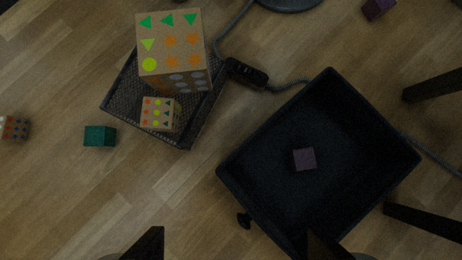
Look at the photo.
To fit around the purple cube at (x=305, y=158), the fingers should spread 0.033 m.
The patterned cube at (x=170, y=33) has a width of 0.060 m.
